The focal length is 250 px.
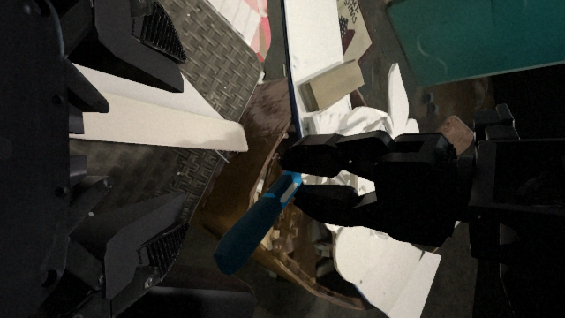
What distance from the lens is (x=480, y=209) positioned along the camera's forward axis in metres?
0.145

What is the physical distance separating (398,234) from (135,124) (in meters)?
0.271

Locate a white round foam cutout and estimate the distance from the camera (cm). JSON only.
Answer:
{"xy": [350, 250], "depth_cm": 53.4}

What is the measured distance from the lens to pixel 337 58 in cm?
51.8

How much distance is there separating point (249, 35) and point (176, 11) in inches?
21.74

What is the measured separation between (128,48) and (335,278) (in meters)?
0.736

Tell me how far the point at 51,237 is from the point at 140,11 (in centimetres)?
10.3

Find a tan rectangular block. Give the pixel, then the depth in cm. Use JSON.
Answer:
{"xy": [343, 80], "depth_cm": 48.0}

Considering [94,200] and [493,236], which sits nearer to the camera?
[94,200]

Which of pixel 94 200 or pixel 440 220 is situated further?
pixel 440 220

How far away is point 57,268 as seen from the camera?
65 millimetres

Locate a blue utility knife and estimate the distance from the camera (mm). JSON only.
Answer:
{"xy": [248, 224], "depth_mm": 218}

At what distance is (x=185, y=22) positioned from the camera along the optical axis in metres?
0.304

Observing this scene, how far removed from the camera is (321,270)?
0.633m

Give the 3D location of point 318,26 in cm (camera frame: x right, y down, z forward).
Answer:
(6.8, -25.2, 47.4)

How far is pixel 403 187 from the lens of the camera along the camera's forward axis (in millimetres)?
193

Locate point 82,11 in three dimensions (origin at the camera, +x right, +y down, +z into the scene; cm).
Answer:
(-6.9, -5.1, 8.6)

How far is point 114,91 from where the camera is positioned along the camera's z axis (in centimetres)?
25.1

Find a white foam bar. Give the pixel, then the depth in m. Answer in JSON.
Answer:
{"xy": [204, 129], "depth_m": 0.301}

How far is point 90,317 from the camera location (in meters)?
0.092

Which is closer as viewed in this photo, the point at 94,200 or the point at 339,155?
the point at 94,200
